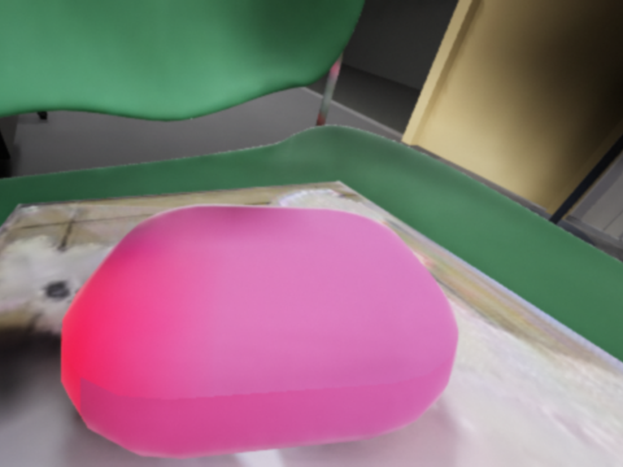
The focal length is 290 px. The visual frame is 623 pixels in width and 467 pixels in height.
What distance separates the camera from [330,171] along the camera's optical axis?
0.912 feet

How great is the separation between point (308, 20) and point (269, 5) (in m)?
0.037

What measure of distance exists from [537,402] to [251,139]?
1.557m

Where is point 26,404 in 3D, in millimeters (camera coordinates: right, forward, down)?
(-74, 71, 44)

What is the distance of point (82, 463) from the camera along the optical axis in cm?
6.2

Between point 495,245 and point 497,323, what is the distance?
3.36 inches

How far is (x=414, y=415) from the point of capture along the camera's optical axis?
64 mm

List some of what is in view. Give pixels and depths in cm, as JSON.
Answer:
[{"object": "pink rounded block", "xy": [146, 365], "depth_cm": 5.0}]

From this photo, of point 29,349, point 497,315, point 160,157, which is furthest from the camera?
point 160,157

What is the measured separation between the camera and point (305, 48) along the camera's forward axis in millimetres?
270

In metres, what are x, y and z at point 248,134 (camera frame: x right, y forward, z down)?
(-0.350, 1.550, -0.544)

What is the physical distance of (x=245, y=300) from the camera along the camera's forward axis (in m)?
0.061

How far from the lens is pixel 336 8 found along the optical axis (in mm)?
257

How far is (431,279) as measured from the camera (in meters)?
0.080

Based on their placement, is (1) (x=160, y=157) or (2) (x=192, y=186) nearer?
(2) (x=192, y=186)

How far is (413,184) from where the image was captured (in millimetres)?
244

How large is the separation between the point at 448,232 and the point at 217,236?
16.9 centimetres

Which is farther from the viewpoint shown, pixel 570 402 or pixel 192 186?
pixel 192 186
